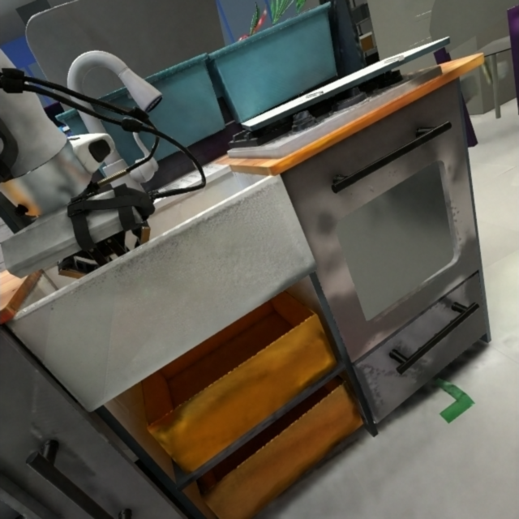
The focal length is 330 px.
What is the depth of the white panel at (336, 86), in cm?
43.6
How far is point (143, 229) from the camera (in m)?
0.447
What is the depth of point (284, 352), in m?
0.515
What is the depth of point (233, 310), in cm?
44.2
